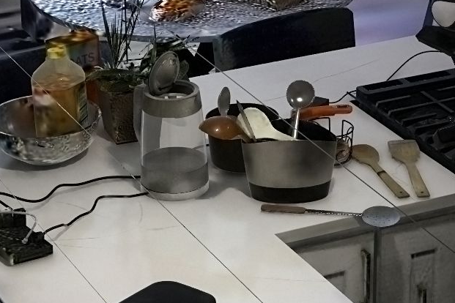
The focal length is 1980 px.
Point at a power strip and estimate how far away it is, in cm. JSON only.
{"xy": [17, 245], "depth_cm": 423.8}
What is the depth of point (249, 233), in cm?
429.5
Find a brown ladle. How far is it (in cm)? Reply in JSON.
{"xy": [212, 129], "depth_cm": 430.0}
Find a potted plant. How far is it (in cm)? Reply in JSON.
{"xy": [108, 78], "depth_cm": 478.6}
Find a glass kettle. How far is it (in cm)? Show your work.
Pixel: (165, 166)
Edges: (160, 55), (176, 193)
Size in pixels = √((176 - 160)² + (193 - 55)²) = 139 px
Real size ≈ 31.3 cm
Distance from the camera = focal length · real size / size in pixels = 1980 · 31.3 / 139 = 445.9 cm
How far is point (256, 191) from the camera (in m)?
4.425
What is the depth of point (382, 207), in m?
4.364
